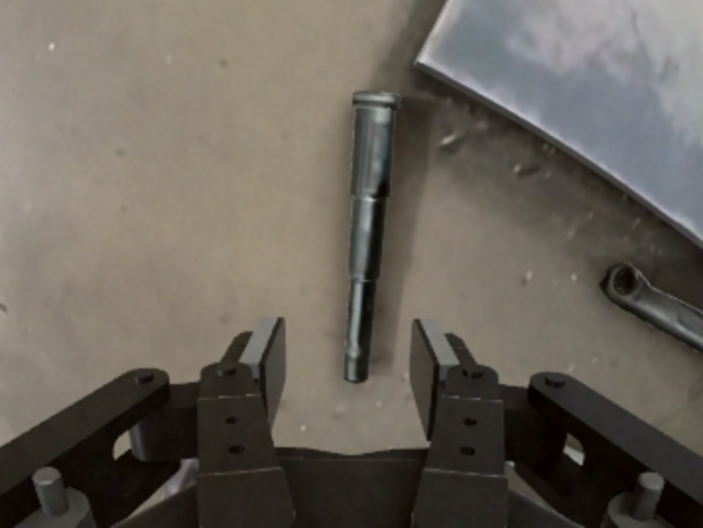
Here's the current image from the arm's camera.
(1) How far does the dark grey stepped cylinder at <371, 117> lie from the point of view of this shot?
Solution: Approximately 246mm
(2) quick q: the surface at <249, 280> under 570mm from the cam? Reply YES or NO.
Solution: YES
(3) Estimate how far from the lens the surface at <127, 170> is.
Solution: Approximately 273mm
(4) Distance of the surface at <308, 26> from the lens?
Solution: Approximately 256mm
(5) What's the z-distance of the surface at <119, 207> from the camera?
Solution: Approximately 278mm
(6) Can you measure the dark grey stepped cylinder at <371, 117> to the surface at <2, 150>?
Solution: Approximately 236mm
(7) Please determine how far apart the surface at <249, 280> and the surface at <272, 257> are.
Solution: Approximately 20mm
